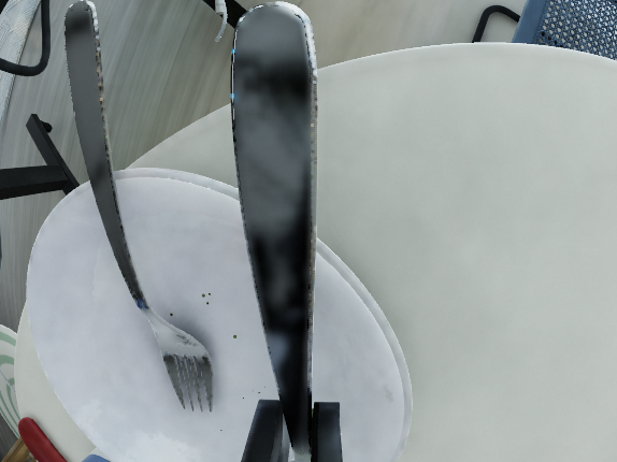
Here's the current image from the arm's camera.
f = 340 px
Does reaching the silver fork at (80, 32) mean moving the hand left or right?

Left, judging by the image.

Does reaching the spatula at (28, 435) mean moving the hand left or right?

Left, judging by the image.

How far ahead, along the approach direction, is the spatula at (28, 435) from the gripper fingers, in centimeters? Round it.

Looks like 7 cm.

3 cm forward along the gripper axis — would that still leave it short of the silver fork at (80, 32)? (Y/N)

N

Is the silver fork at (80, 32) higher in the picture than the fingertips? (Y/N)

Y.

